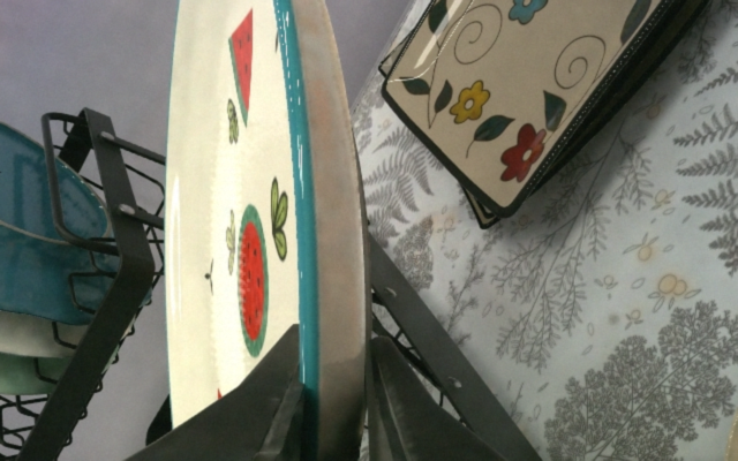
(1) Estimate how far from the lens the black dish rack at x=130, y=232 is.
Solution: Roughly 388 mm.
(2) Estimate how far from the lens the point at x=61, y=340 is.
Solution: Roughly 372 mm.
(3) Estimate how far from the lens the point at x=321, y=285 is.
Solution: Roughly 111 mm.
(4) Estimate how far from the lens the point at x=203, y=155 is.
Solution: Roughly 273 mm.
